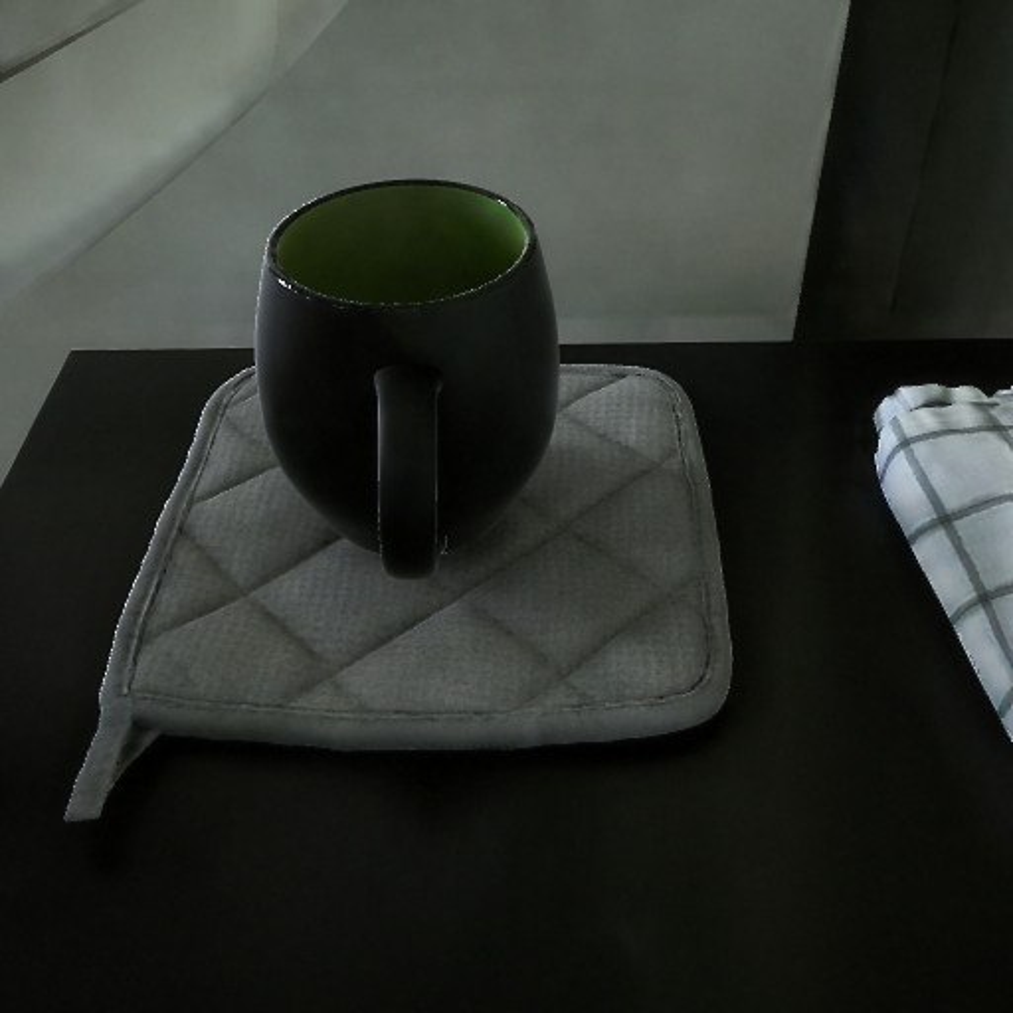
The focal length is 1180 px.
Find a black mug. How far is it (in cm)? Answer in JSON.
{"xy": [349, 331], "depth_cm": 34.9}
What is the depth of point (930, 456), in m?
0.439
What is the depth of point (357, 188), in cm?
40.5
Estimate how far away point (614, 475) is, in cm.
45.8
